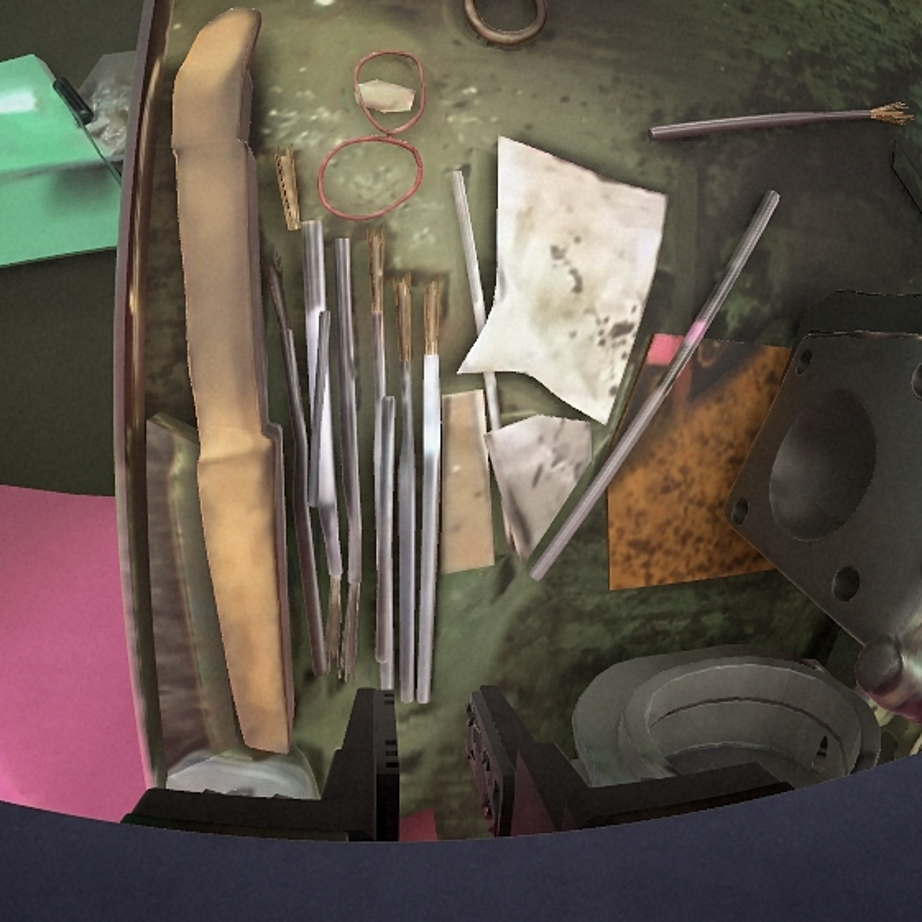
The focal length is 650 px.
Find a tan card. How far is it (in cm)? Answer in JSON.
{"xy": [470, 505], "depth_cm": 21.2}
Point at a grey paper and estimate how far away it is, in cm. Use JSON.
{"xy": [551, 459], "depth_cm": 20.9}
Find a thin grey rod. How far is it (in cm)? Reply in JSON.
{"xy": [464, 221], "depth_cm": 19.0}
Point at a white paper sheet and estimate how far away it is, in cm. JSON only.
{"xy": [564, 316], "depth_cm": 19.6}
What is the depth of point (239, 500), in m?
0.18
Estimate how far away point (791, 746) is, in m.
0.19
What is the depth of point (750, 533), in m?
0.18
